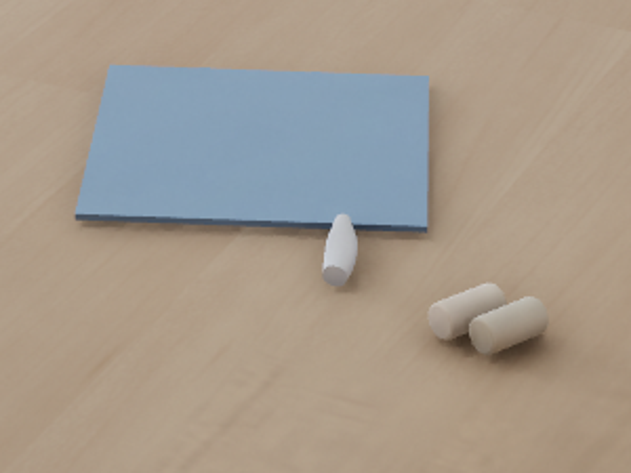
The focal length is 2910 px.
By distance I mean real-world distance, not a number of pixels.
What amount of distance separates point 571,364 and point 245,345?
0.065 m

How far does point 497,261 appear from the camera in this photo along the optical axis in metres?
0.619

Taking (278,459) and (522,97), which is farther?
(522,97)

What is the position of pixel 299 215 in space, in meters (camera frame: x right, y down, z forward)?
(-0.003, -0.005, 0.630)

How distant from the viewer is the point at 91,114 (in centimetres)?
67.8

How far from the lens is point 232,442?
21.81 inches

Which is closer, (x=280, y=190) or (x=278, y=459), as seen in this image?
(x=278, y=459)

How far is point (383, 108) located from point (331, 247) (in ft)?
0.241

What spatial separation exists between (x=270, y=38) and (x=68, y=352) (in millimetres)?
157

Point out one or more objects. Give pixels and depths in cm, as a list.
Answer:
- blue square sheet (207, 175): 64.6 cm

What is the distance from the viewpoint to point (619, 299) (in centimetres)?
60.5

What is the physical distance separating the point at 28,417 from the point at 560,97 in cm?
18.5

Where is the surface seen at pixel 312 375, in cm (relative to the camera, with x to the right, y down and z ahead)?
(-0.1, 2.7, 57.6)

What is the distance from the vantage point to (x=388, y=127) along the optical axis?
66.9cm

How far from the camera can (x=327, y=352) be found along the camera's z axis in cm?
58.4

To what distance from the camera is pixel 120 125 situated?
2.189 ft

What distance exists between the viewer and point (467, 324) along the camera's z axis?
0.586 meters
